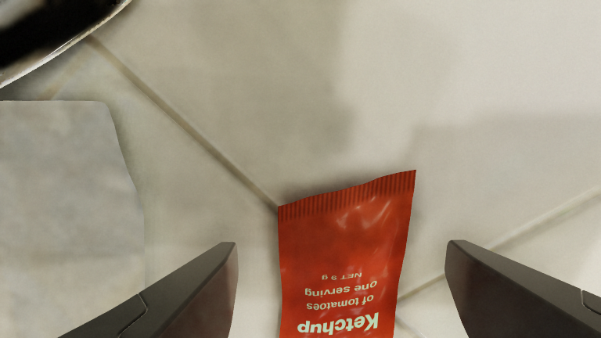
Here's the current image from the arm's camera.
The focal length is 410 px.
<question>Which is nearer in depth, the spot at (253, 98) or the spot at (37, 301)?</question>
<answer>The spot at (253, 98).</answer>
<question>Which is nearer in depth, the spot at (186, 46) or the red ketchup packet at (359, 255)?</question>
<answer>The spot at (186, 46).</answer>
<question>Which is nearer in depth, the spot at (211, 259) or the spot at (397, 270)?</question>
<answer>The spot at (211, 259).</answer>
<question>What depth would a depth sensor at the camera report for the spot at (330, 232)? (in m) A rough figure will do.</question>
<answer>0.11 m.</answer>
<question>Check: the spot at (257, 145) nearer than 0.2 m to camera? Return a boolean.</question>
<answer>True</answer>
